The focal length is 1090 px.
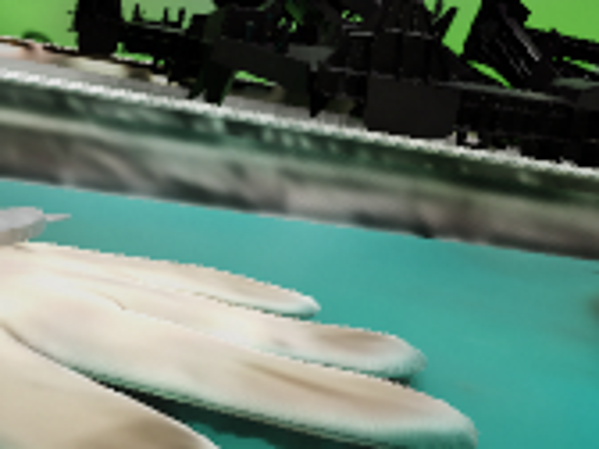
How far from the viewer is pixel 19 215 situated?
0.826 feet

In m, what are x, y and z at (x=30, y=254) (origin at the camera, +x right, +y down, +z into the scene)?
(-0.061, 0.007, 0.240)

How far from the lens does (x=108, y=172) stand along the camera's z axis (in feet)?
1.325

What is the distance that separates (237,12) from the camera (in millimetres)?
612

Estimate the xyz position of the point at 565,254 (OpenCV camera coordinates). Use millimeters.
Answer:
(114, 13, 490)

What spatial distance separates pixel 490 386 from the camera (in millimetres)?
243

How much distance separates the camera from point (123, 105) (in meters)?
0.401

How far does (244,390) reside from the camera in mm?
180

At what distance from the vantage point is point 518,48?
0.815 m

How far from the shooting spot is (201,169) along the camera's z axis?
41.8cm

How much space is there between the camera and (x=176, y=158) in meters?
0.413
